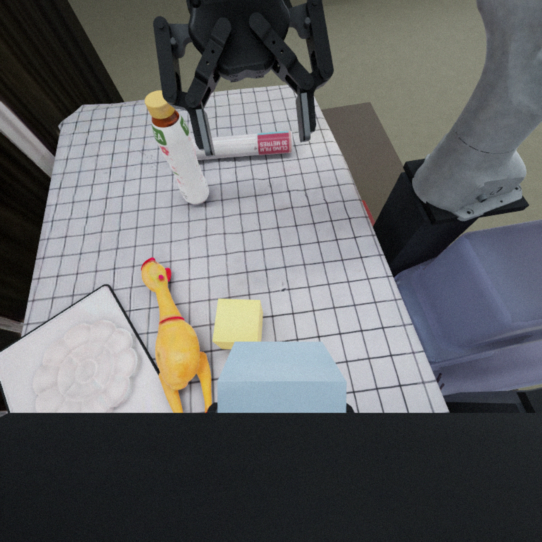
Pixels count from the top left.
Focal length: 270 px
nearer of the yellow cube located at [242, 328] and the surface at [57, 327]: The yellow cube located at [242, 328].
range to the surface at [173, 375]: 41.9 centimetres.
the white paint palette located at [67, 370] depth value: 47.7 centimetres.
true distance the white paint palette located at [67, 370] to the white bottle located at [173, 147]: 43.2 centimetres.
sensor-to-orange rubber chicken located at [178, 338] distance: 44.1 centimetres.
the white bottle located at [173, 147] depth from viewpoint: 47.9 centimetres.
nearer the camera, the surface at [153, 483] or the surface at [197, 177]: The surface at [153, 483].
